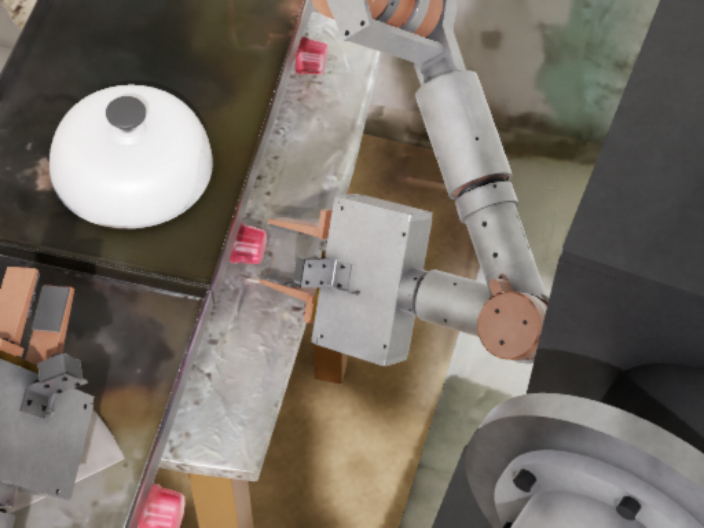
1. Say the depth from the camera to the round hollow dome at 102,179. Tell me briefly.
That's 125 cm.
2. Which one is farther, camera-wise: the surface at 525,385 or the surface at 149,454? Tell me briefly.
The surface at 525,385 is further.
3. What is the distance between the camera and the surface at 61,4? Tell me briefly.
Roughly 144 cm.
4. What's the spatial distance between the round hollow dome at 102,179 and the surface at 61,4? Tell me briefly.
Approximately 29 cm.
